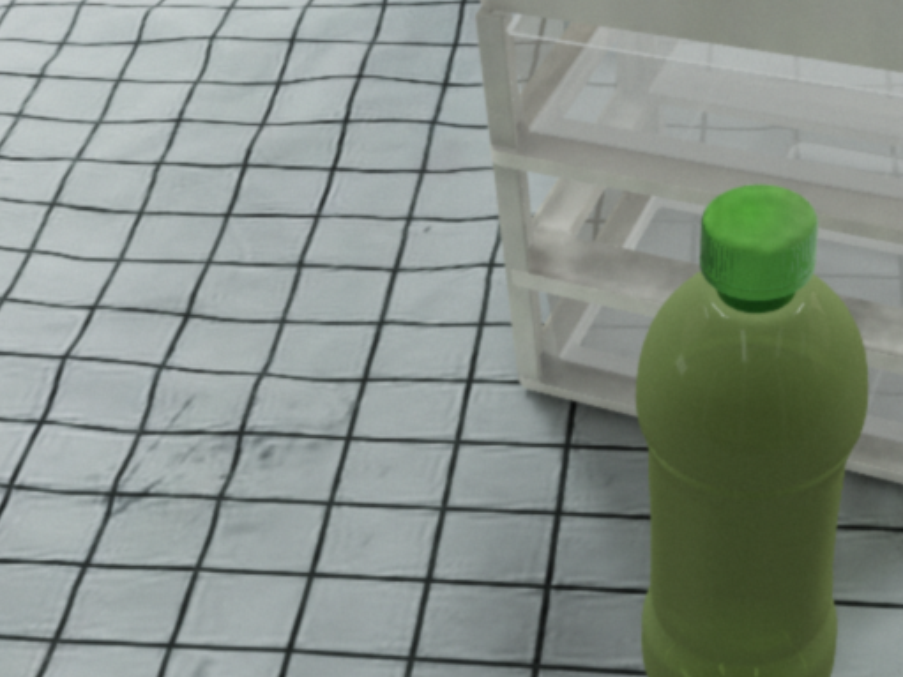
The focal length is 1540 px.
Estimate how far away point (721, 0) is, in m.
0.506
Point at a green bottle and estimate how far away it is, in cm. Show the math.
Location: (766, 513)
Opposite edges: (650, 503), (838, 503)
Size in pixels = 838 − 650 = 188 px
Actual size ≈ 5.7 cm
Distance from the camera = focal length × actual size / size in pixels = 1540 × 5.7 / 188 = 46.7 cm
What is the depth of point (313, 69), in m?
0.863
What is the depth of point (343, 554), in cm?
62.2
